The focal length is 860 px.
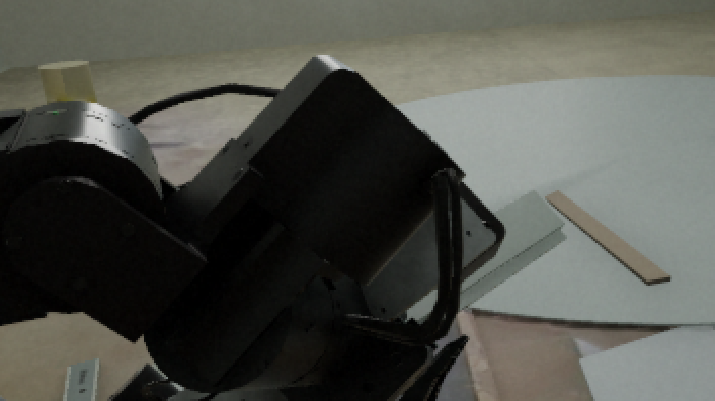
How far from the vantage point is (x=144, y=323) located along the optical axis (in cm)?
29.3

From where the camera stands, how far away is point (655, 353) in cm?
104.9

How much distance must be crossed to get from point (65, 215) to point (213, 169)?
6.9 centimetres

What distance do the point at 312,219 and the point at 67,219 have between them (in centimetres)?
7.9

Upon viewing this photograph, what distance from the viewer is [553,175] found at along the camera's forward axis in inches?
67.51

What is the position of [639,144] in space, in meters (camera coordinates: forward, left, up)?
(1.888, -0.642, 0.128)

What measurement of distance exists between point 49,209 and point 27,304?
0.113ft

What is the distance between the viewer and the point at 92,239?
0.282 m

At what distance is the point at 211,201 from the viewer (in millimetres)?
309

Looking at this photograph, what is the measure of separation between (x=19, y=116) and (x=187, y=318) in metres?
0.090

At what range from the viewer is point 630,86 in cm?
236.4

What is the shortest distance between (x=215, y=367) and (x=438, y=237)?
3.56 inches

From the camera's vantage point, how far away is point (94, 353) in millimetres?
1165

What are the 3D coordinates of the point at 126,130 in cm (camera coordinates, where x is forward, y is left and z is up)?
(32.4, 8.0, 2.5)

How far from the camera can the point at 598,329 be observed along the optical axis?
3.739 feet

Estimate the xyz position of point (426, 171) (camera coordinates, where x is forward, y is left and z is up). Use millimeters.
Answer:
(314, -26, 11)

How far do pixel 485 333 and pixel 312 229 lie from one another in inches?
35.37

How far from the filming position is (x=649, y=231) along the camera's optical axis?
140.9cm
